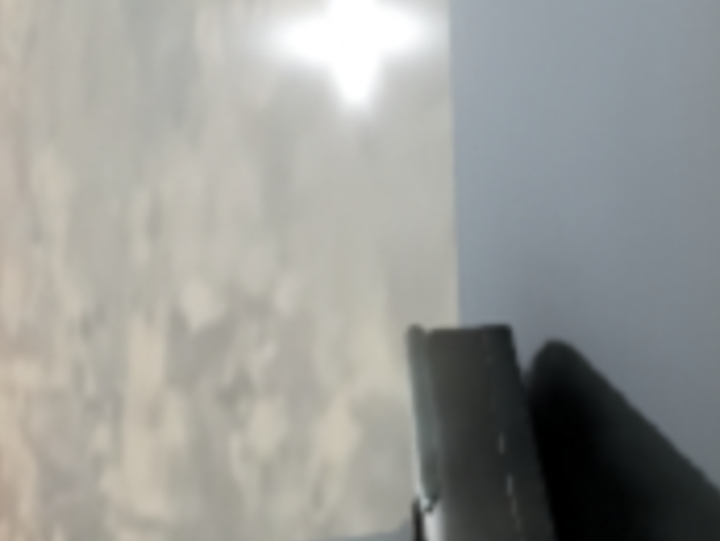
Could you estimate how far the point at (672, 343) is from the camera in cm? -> 15.3 cm
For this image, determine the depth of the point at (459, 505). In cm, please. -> 14.1 cm
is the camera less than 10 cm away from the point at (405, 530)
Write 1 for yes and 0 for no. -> 0
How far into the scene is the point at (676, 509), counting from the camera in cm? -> 15.3 cm
